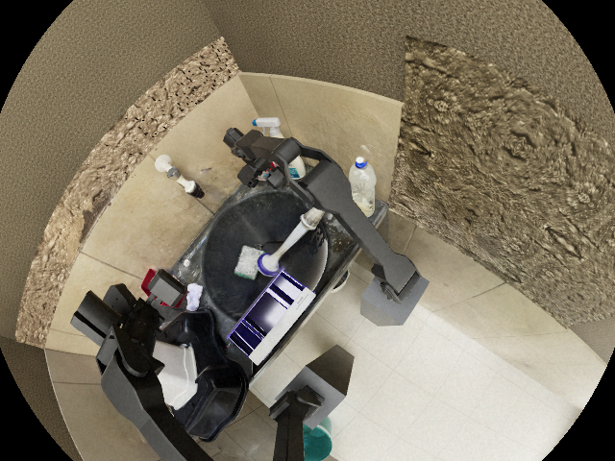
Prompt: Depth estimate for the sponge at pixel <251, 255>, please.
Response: It's roughly 84.7 cm from the lens.

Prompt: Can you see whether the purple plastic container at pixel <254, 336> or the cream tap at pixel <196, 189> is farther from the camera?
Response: The purple plastic container is deeper.

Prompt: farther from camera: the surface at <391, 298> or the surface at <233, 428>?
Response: Probably the surface at <233, 428>.

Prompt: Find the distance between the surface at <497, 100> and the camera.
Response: Depth: 20.6 cm.

